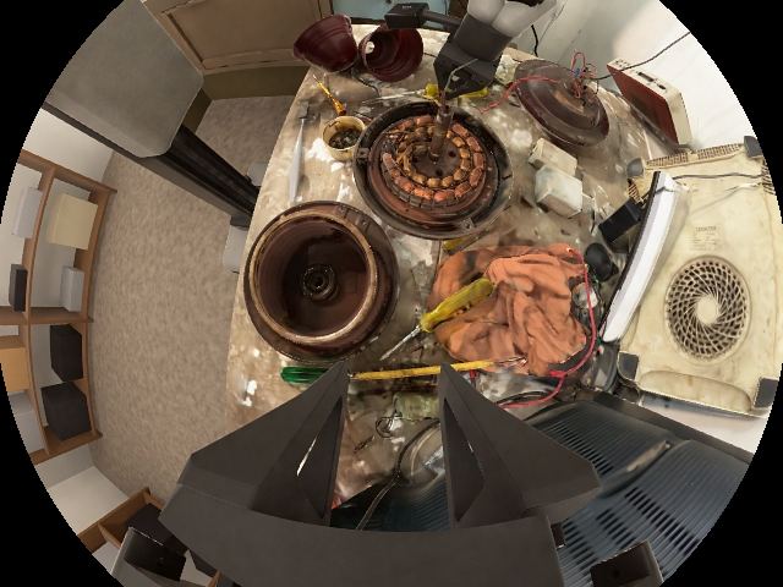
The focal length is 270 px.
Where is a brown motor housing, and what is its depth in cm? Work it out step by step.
Position in the image: (328, 317)
Edge pixels: (321, 200), (321, 364)
Size in the image = 364 - 200 = 164 px
Physical size ~ 19.7 cm
Depth = focal length * physical size / size in the image = 270 * 19.7 / 164 = 32.4 cm
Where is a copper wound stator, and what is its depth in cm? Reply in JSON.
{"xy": [445, 154], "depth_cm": 28.9}
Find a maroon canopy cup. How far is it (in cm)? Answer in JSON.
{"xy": [389, 56], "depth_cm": 35.3}
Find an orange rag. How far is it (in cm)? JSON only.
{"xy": [543, 327], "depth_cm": 27.6}
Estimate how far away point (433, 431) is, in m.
0.336
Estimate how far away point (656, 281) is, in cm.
25.9
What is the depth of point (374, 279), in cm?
28.7
